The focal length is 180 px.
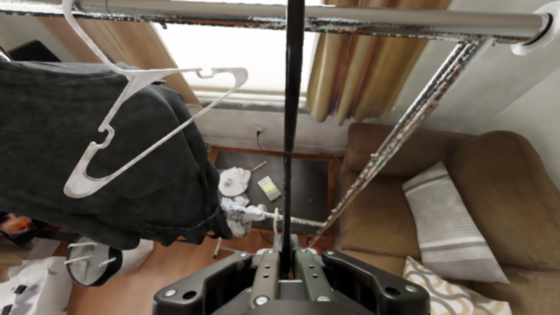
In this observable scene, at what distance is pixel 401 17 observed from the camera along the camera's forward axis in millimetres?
164

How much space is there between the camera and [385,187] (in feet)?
4.396

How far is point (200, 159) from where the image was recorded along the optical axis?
25.59 inches

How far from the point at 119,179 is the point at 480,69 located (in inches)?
72.17

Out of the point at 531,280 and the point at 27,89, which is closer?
the point at 27,89

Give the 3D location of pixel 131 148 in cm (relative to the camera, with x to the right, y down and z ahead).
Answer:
(-36.6, -2.3, 45.5)

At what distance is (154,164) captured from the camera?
50.1cm

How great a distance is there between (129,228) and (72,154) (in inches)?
14.85

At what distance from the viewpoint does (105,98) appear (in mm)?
371

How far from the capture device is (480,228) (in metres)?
0.986

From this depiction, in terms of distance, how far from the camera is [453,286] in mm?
869

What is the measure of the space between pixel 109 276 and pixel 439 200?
2.056 m

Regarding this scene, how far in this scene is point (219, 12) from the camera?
186mm

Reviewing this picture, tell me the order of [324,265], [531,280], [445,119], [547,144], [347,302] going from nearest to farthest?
[347,302] < [324,265] < [531,280] < [547,144] < [445,119]

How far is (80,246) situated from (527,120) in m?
3.027

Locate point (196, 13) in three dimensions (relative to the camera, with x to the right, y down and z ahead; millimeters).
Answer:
(-86, -149, 190)

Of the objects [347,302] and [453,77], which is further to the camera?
[453,77]
